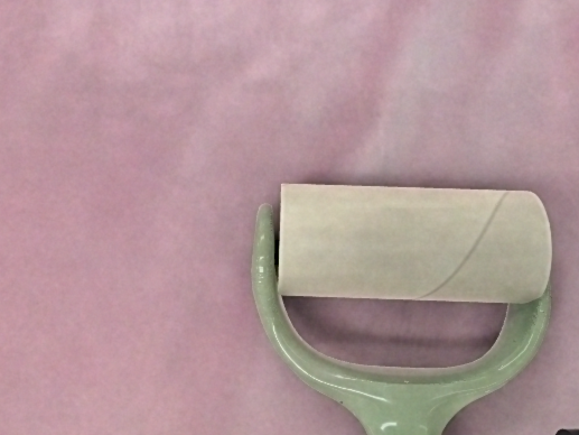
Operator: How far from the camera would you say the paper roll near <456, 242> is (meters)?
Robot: 0.225 meters
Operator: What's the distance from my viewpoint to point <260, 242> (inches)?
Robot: 9.0 inches
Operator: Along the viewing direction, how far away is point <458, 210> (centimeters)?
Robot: 23.0 centimeters
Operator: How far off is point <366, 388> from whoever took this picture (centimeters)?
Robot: 22.7 centimeters
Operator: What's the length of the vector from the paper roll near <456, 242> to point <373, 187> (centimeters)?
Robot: 3.8 centimeters
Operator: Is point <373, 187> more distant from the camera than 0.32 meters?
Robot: nope
